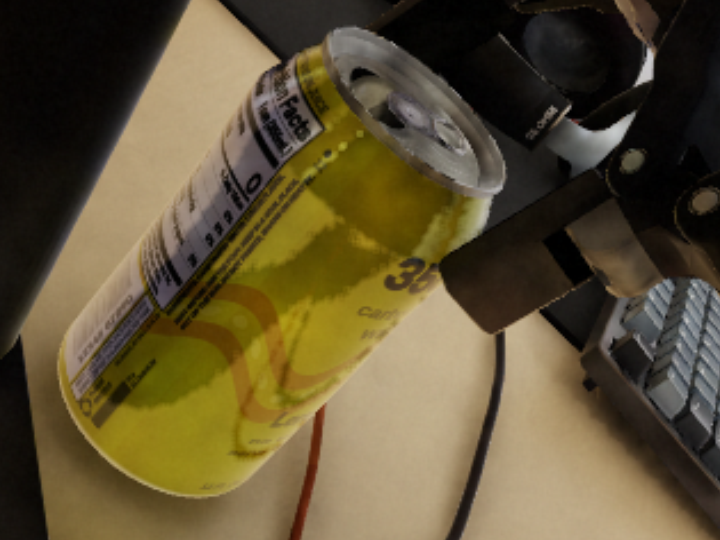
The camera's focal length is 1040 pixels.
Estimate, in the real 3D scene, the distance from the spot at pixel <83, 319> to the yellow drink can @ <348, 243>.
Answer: 88mm
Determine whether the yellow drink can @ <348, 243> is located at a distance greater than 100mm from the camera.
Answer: yes
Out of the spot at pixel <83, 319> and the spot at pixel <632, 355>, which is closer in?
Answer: the spot at pixel <83, 319>
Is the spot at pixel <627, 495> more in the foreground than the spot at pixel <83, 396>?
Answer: no
